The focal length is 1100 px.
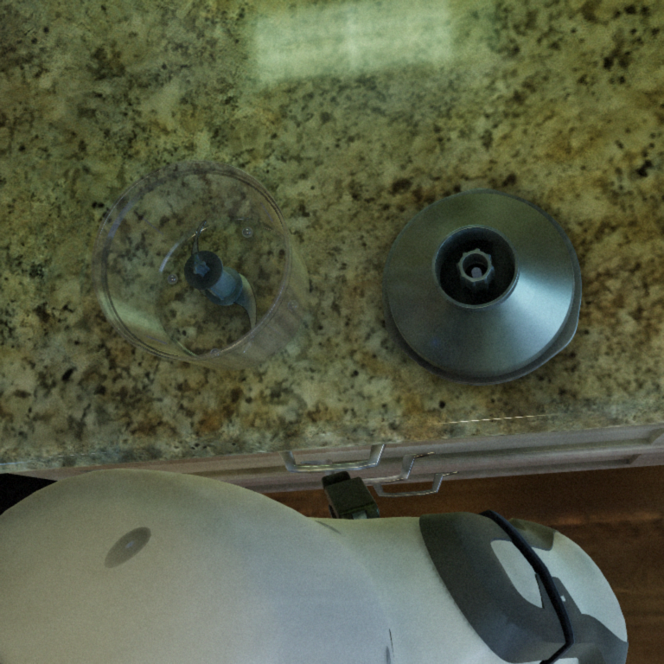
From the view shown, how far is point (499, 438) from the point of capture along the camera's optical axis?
99.1 centimetres

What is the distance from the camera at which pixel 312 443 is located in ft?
2.598

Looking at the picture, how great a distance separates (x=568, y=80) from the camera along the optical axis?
800 millimetres

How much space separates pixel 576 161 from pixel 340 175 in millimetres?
173

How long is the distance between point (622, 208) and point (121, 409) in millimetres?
393

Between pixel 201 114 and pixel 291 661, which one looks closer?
pixel 291 661

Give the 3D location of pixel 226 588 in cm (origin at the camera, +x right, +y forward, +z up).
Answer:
(-2.4, 24.5, -5.7)

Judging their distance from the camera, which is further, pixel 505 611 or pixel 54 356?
pixel 54 356

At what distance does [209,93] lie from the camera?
853 mm

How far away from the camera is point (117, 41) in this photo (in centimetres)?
87.7

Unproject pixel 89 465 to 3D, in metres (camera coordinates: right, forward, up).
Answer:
(-0.184, 0.830, -0.101)

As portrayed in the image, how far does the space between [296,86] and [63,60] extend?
0.196 metres

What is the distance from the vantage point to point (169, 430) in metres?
0.808

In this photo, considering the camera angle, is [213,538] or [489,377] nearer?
[213,538]

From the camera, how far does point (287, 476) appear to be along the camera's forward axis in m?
1.292

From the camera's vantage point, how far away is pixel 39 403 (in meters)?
0.832

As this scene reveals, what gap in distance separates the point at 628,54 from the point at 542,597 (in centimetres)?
49.3

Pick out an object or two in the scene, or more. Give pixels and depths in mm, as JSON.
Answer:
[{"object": "drawer handle", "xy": [289, 459], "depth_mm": 892}, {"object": "food processor blade", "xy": [240, 291], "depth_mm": 791}]
